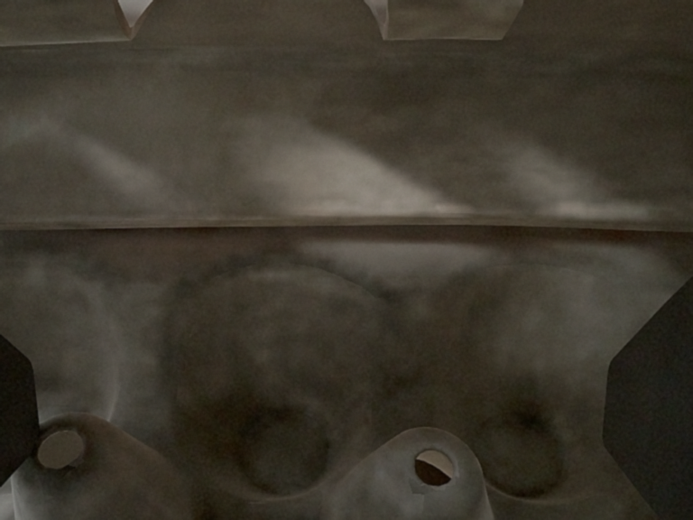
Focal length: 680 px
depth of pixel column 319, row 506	11.1 cm
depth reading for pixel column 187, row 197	12.5 cm
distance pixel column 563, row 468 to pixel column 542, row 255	4.3 cm
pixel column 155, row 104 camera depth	12.6 cm
